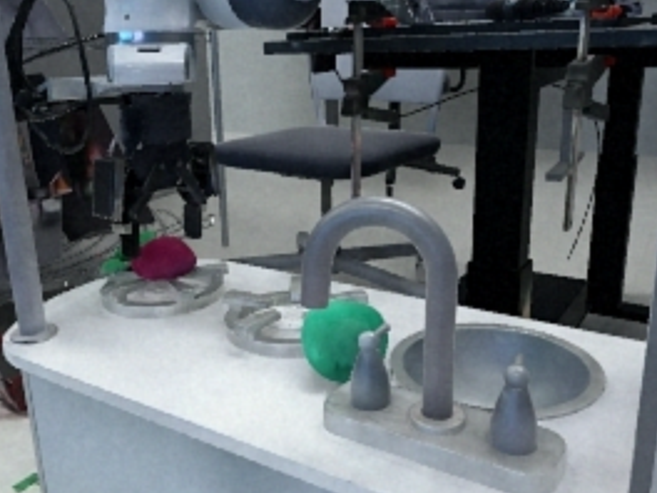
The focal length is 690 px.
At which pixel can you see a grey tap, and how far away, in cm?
(317,282), 45.0 cm

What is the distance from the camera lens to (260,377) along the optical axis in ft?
1.822

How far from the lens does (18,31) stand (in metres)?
0.626

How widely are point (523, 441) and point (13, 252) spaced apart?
44.8 centimetres

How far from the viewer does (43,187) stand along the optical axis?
1.894m

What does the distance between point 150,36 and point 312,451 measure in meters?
0.400

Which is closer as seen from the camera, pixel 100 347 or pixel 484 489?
pixel 484 489

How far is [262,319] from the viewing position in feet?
1.974

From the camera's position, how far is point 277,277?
2.567ft

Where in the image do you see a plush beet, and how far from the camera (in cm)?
(165, 257), 70.0 cm

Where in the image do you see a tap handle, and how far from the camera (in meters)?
[364, 392], 0.473 meters

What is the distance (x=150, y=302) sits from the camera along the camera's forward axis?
0.680 metres

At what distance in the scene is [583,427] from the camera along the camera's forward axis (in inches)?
19.14

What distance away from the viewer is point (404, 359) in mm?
587

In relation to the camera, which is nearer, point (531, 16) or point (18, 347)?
point (18, 347)

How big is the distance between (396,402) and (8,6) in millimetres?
1427

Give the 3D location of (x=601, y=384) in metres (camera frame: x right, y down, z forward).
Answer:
(0.200, 0.103, 0.536)

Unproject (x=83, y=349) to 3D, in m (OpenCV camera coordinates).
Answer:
(-0.223, 0.093, 0.606)

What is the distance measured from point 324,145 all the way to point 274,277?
0.883m

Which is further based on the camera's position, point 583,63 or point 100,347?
point 583,63
